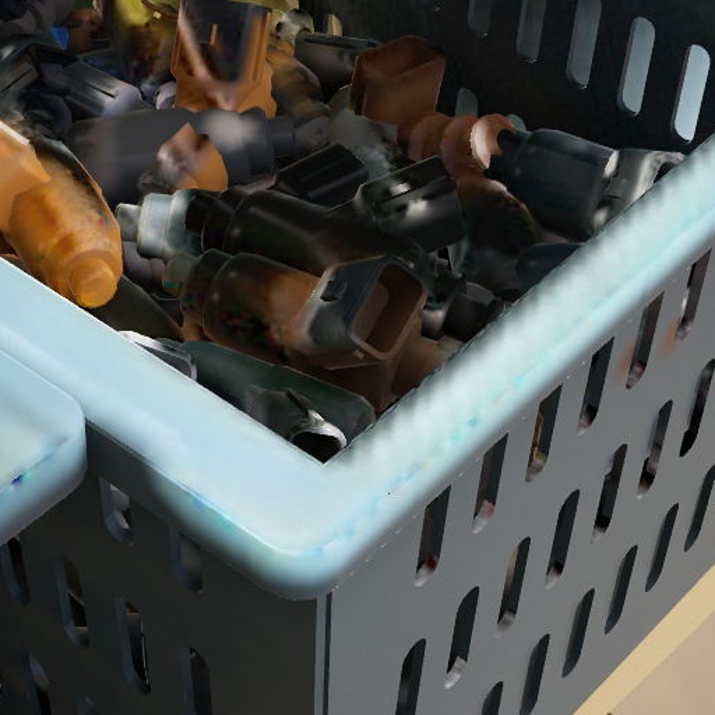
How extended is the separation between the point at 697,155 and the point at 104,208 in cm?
12.6

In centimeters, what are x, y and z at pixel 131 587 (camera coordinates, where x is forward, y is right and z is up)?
(29.2, -3.1, -3.1)

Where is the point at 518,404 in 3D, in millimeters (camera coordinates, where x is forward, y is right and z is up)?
(257, 19, -6)

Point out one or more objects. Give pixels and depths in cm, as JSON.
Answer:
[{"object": "injector", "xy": [23, 169], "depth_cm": 37.8}]

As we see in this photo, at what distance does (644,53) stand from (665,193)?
6.41 inches

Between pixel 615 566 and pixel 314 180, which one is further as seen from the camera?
pixel 314 180

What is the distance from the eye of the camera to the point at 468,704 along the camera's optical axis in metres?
0.326

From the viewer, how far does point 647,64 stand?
439mm

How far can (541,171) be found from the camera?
0.397 metres

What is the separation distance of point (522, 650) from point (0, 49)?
17.4cm

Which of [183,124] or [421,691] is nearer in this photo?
[421,691]

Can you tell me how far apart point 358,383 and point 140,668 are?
60 millimetres

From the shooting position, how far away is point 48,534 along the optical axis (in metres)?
0.301

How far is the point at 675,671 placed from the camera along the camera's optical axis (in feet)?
5.078

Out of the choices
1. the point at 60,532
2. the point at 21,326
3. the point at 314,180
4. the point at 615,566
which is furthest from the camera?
the point at 314,180

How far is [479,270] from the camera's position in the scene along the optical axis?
38.9cm

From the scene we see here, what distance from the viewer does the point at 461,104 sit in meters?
0.463

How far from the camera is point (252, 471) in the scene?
241mm
